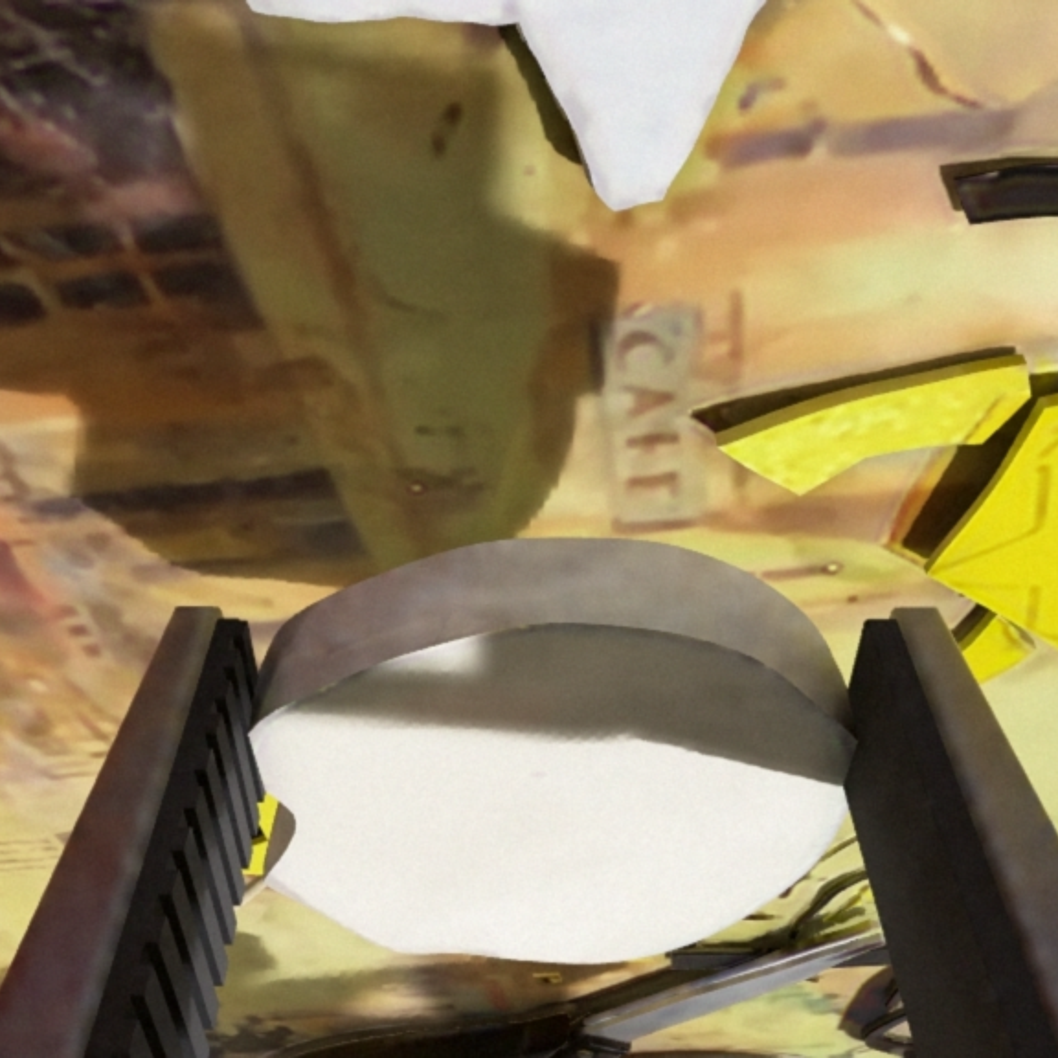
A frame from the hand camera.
How far off is the small yellow foam scrap at (x=978, y=406) from whoever took this picture? Answer in cm. Leave out the unit.
Answer: 16.1
how long the small yellow foam scrap at (x=978, y=406) in real life
Answer in cm. Leave out the unit.
Answer: 4.0
